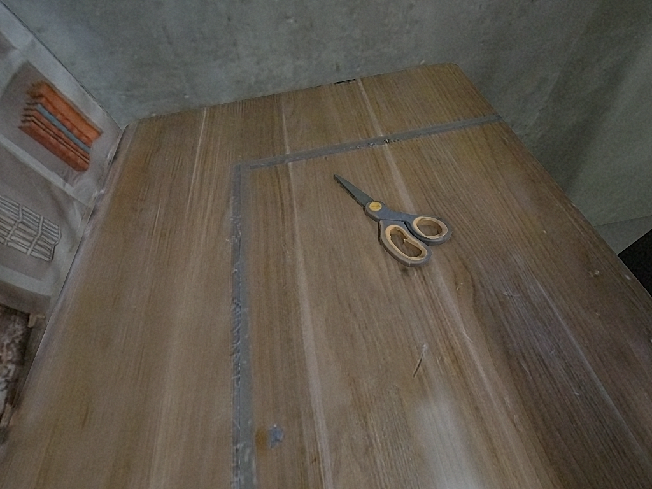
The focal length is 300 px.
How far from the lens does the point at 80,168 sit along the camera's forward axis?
51.9cm

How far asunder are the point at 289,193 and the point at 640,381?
474 millimetres

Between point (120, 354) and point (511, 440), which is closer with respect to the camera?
point (511, 440)

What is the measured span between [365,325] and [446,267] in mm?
131

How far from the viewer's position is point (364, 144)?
53.5cm

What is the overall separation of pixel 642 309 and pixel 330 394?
36.0cm

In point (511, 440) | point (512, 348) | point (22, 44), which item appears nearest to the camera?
point (511, 440)

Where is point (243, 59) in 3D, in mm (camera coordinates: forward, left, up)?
(598, 166, 372)

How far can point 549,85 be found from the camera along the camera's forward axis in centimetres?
74.7

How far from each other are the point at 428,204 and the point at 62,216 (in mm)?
576

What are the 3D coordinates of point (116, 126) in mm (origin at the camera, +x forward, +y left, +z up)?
(632, 445, 251)

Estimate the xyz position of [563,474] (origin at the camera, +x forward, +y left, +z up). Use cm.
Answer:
(26.3, -21.0, -20.3)

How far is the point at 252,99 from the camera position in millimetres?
660

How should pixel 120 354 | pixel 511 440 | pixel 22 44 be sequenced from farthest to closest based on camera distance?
1. pixel 22 44
2. pixel 120 354
3. pixel 511 440

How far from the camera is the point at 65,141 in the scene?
51.2 cm

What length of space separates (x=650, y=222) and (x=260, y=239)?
1.831 metres

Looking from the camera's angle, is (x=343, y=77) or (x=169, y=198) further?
(x=343, y=77)

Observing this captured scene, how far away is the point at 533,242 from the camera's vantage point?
1.286ft

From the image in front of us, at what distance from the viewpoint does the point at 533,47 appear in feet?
2.183

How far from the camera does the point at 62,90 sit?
52.2cm

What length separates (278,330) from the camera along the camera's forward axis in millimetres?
362

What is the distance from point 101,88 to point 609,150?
4.697 feet

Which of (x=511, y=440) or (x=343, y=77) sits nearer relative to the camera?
(x=511, y=440)
